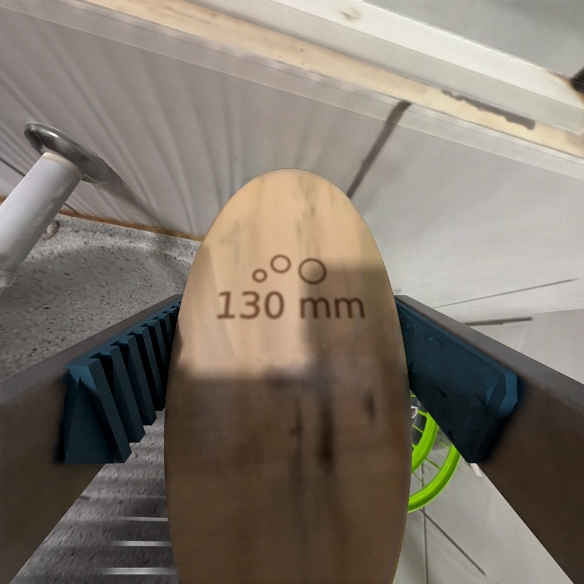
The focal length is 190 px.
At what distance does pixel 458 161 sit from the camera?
0.130m

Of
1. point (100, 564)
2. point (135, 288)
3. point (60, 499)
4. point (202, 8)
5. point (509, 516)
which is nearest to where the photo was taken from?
point (60, 499)

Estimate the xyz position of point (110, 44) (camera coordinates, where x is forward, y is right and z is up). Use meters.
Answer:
(0.098, -0.095, 0.130)

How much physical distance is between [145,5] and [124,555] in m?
0.498

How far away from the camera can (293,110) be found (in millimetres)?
115

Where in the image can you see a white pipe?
[23,223]

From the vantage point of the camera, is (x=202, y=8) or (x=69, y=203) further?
(x=69, y=203)

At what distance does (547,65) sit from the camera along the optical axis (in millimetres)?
115

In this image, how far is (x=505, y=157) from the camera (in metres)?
0.124

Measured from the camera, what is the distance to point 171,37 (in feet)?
0.305

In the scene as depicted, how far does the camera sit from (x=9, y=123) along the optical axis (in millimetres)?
149

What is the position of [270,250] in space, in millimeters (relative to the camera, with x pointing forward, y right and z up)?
(65, -8, 14)

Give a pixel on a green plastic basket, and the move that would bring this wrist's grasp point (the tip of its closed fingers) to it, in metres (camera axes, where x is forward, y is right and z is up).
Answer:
[428,433], offset (0.457, 0.387, -0.387)

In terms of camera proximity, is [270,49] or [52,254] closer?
[270,49]

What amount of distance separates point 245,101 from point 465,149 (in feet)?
0.472

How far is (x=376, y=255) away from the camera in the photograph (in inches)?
2.66

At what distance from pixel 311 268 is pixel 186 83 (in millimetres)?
141

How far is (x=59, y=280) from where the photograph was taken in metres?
0.288

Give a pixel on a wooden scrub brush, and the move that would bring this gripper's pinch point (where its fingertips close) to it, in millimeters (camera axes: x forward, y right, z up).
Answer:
(300, 275), offset (-11, 3, 18)

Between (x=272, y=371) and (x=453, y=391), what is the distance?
4.2 centimetres
